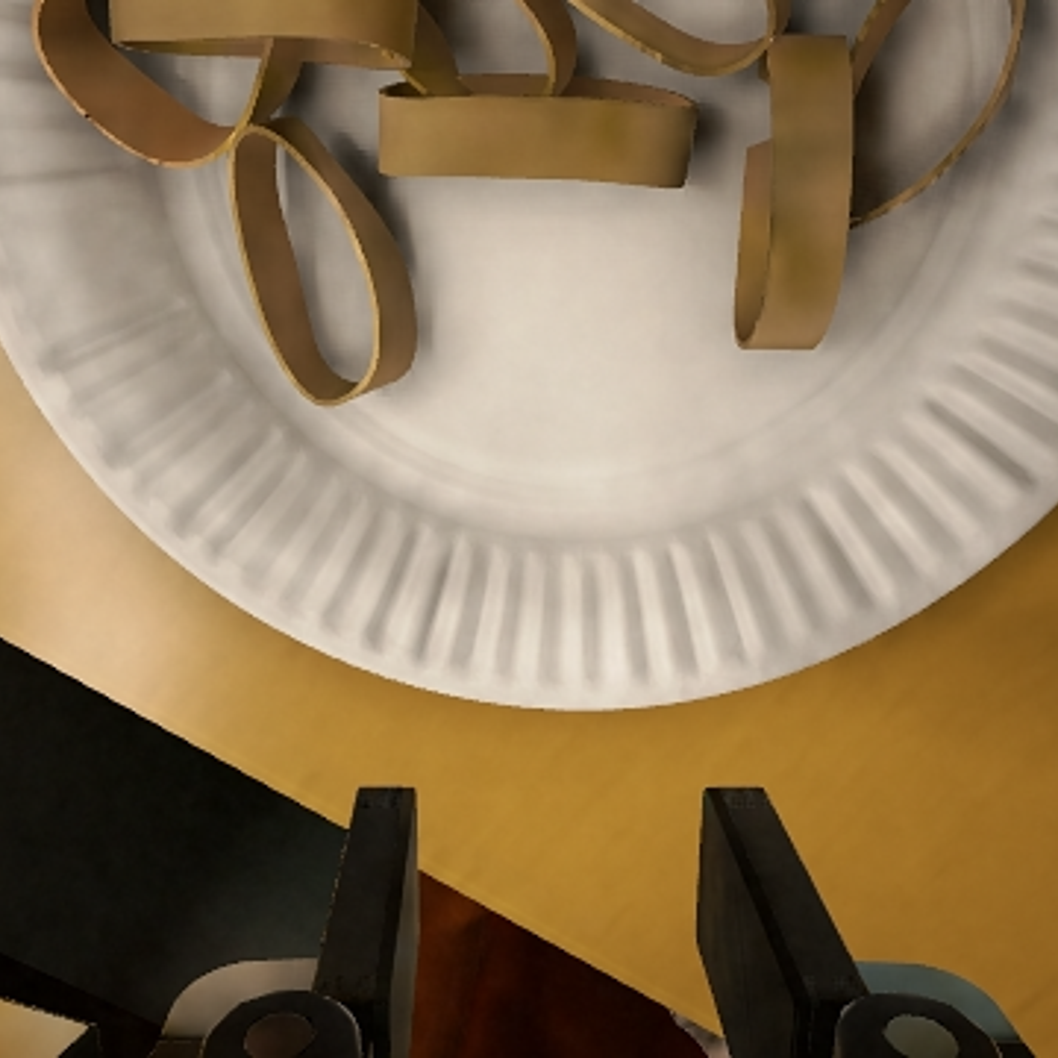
Looking at this picture, how long is the tan rubber band at (x=774, y=239)?
[1] 52 mm
[2] 36 mm

[1] 52 mm

